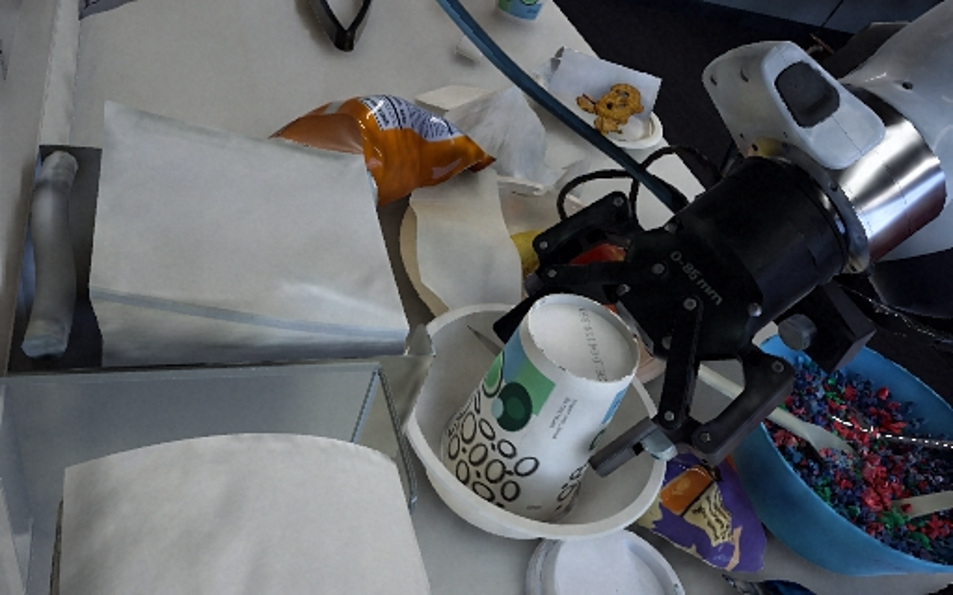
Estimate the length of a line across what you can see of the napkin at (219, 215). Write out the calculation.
Real size ≈ 12.5 cm
Edge pixels: (98, 195), (385, 243)
Size in the image = √((385 - 98)² + (243 - 195)²) = 291 px
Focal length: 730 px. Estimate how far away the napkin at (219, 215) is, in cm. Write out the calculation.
Depth = focal length · real size / size in the image = 730 · 12.5 / 291 = 31.4 cm
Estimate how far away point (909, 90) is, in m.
0.348
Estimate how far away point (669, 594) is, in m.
0.389
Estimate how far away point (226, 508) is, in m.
0.153
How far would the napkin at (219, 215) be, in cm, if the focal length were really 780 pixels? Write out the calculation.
Depth = focal length · real size / size in the image = 780 · 12.5 / 291 = 33.5 cm
